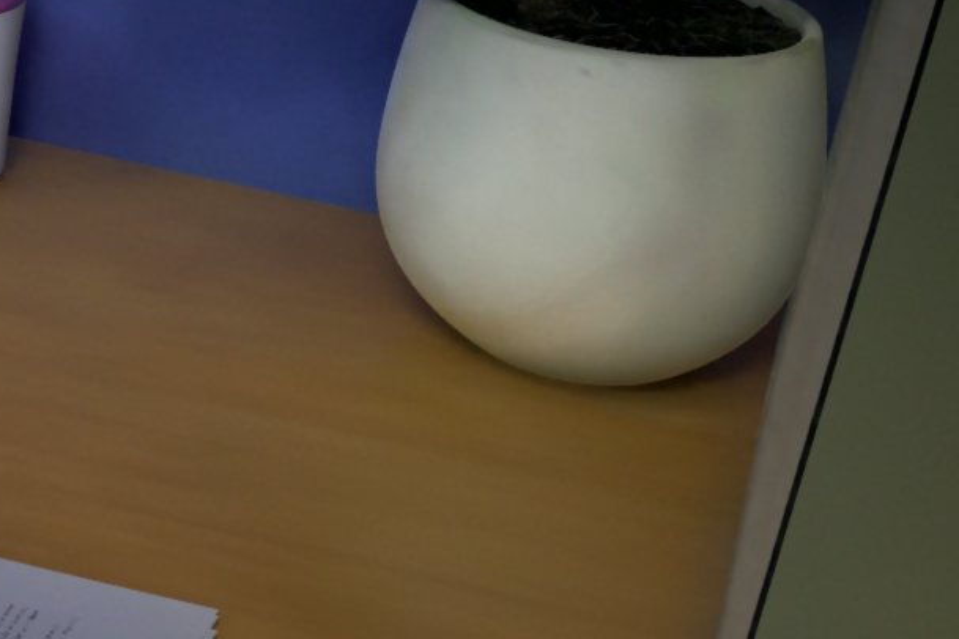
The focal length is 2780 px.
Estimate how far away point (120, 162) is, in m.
1.380
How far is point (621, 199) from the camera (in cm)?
112.2
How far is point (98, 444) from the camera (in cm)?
108.7
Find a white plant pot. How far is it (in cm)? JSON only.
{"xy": [662, 236], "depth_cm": 112.8}
